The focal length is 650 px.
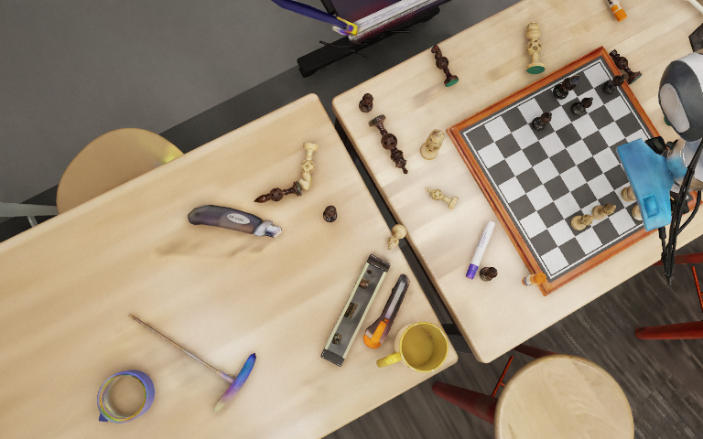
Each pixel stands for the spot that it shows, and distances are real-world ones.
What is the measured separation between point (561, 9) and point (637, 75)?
208 millimetres

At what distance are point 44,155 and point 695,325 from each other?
7.075ft

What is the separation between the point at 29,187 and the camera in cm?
219.9

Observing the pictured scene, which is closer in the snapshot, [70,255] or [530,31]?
[70,255]

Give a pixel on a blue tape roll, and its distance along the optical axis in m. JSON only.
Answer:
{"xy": [104, 390], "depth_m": 1.136}

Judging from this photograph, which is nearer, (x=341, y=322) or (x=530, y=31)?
(x=341, y=322)

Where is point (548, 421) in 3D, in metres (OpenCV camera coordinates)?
(0.462, 0.473, 1.522)

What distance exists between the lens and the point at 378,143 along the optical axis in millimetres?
1285

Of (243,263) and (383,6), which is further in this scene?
(383,6)

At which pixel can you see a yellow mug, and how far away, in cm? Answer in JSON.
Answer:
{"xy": [428, 338], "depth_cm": 122.5}

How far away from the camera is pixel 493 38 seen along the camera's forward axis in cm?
133.7

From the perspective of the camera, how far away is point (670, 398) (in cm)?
222.7

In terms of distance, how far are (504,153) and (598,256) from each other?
26.8 cm

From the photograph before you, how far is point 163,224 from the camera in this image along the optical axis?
1233mm

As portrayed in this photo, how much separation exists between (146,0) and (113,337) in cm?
152.8

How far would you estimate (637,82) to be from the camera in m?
1.340

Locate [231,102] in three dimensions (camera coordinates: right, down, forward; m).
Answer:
(-0.424, -0.411, 2.291)

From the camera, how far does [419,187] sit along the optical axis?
4.186 feet

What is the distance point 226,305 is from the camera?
3.987ft
